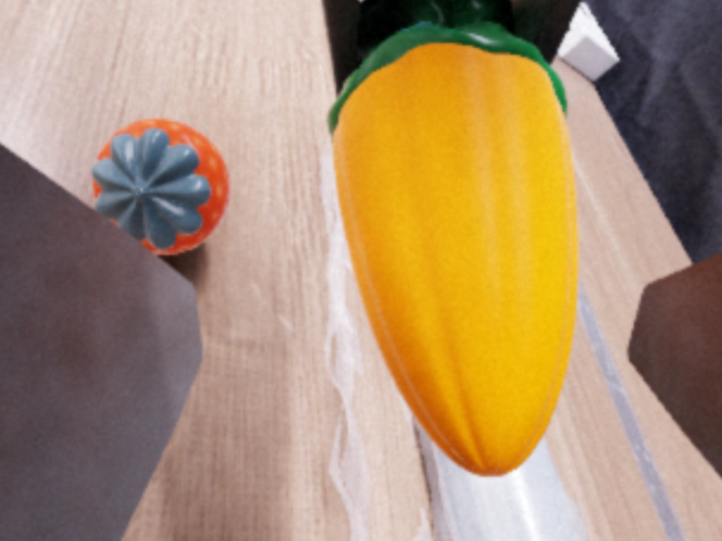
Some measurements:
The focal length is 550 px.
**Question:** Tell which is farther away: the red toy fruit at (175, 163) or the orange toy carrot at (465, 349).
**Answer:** the red toy fruit

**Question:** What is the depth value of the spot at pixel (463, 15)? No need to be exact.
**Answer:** approximately 9 cm

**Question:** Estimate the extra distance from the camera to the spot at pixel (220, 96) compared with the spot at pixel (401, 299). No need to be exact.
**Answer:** approximately 20 cm

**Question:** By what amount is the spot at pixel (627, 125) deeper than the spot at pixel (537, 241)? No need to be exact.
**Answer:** approximately 63 cm

